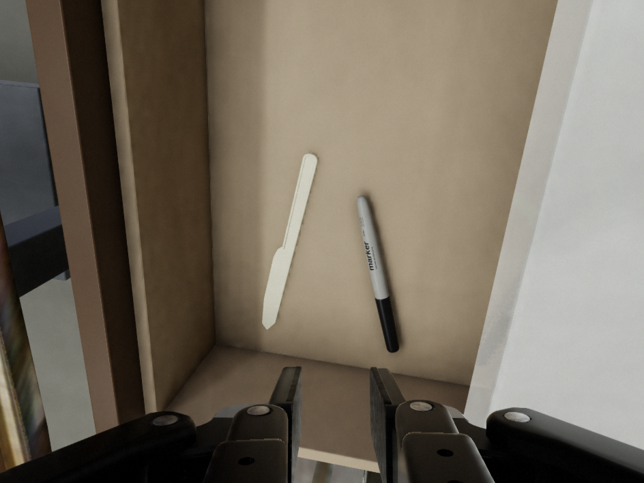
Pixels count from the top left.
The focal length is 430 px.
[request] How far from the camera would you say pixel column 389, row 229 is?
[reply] 33.8 cm
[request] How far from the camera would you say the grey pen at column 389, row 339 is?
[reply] 35.6 cm
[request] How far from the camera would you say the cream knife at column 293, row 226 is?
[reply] 35.1 cm
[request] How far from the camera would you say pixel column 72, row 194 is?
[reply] 23.2 cm
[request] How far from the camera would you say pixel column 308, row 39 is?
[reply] 30.4 cm
